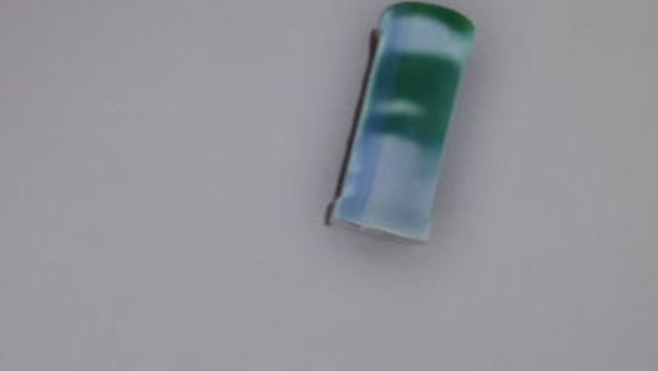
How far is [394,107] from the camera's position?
11.8 centimetres

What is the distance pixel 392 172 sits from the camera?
0.116 meters

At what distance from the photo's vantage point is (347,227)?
0.407ft

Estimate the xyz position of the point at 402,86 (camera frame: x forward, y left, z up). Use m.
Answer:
(0.119, -0.011, 0.014)

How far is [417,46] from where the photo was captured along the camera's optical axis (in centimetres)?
12.0

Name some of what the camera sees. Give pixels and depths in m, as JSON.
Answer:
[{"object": "thread spool", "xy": [388, 130], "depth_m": 0.118}]

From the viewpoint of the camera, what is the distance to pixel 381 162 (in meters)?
0.117

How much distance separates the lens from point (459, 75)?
0.123 metres

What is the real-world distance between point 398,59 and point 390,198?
0.021 metres

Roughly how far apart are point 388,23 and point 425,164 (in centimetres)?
2.2

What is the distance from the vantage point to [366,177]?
0.384 ft

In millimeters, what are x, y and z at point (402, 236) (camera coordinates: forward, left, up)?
(120, -11, -8)

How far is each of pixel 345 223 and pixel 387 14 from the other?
1.27 inches

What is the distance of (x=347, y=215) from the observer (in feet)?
0.381
